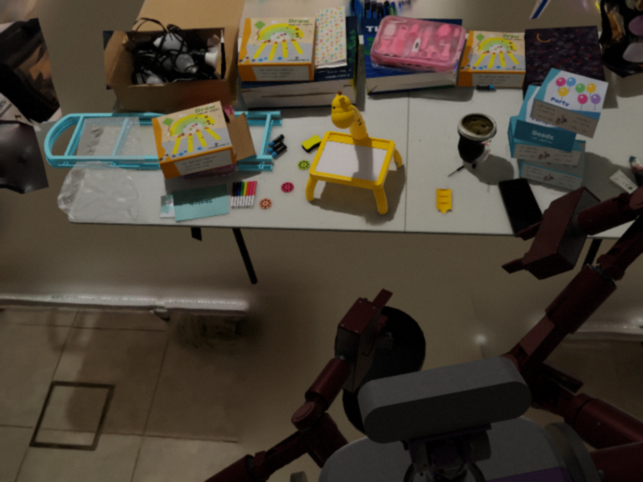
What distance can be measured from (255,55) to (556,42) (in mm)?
840

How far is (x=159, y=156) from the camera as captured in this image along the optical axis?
5.452 ft

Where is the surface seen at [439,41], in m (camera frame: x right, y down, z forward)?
(0.327, -0.555, 1.819)

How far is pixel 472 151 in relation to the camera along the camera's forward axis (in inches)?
64.34

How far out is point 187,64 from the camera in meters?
1.880

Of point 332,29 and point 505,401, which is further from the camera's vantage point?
point 332,29

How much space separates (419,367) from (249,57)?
960 mm

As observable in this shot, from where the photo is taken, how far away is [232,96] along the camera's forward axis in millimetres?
1871

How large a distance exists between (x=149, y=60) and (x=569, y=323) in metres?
1.411

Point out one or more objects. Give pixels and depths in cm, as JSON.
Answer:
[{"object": "yellow drawing board", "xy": [343, 165], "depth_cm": 162.4}, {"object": "light blue plastic rack", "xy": [72, 157], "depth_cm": 183.2}, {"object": "toy box", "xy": [278, 62], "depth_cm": 177.3}, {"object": "blue box", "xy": [555, 156], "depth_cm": 158.8}, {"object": "pink kit case", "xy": [407, 53], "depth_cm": 180.4}]

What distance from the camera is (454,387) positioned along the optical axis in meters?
0.596

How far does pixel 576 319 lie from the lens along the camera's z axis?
1.054 m

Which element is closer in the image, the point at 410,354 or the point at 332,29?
the point at 410,354

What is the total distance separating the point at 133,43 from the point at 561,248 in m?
1.432

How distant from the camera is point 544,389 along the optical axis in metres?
1.116

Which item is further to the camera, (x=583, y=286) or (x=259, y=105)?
(x=259, y=105)

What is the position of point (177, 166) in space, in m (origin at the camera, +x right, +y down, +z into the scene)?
(-0.366, -0.191, 1.669)

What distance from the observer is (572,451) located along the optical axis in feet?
2.492
